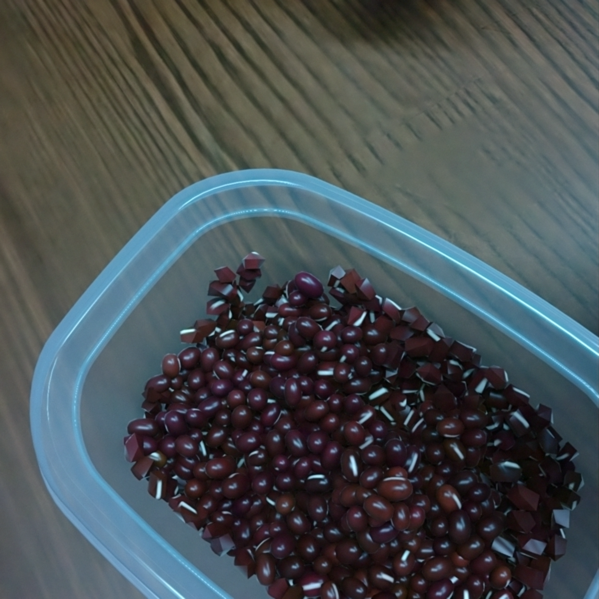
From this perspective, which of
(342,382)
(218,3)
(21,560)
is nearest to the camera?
(342,382)

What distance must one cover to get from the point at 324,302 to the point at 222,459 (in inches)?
2.37

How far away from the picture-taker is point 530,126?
0.989 ft

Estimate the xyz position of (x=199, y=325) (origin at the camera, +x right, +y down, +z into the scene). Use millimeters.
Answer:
(-33, 8, 237)

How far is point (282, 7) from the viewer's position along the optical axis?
335 mm

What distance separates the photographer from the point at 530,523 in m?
0.20

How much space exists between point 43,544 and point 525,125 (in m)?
0.25

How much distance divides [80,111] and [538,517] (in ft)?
0.81

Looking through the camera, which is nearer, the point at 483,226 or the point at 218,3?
the point at 483,226

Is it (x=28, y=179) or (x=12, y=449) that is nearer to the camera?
(x=12, y=449)

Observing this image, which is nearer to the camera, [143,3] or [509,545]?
[509,545]

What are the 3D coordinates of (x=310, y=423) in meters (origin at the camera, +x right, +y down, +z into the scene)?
(0.004, 0.038, 0.219)

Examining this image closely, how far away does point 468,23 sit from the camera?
325 millimetres

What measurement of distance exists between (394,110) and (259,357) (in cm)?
13.7

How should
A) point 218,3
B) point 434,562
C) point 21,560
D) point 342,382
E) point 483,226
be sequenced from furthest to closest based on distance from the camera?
1. point 218,3
2. point 483,226
3. point 21,560
4. point 342,382
5. point 434,562

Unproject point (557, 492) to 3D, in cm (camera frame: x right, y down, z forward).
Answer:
(7.5, 5.6, 20.8)

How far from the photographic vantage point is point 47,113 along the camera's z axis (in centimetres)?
31.7

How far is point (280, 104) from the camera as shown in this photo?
12.31 inches

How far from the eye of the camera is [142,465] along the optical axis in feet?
0.70

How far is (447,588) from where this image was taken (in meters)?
0.19

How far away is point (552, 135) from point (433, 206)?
2.41 inches

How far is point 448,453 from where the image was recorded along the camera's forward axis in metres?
0.21

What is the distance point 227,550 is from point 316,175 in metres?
0.16
